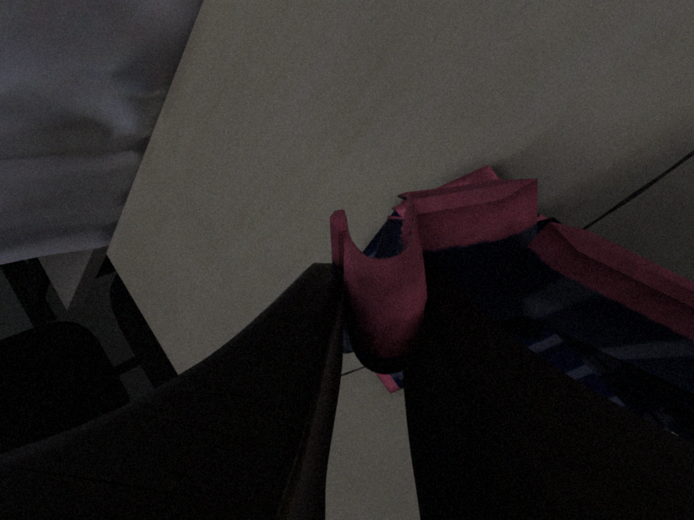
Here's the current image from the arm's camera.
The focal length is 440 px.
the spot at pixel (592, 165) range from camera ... 26.0cm
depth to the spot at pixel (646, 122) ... 23.8cm
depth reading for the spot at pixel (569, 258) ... 7.8cm
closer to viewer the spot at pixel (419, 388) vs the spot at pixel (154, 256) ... the spot at pixel (419, 388)
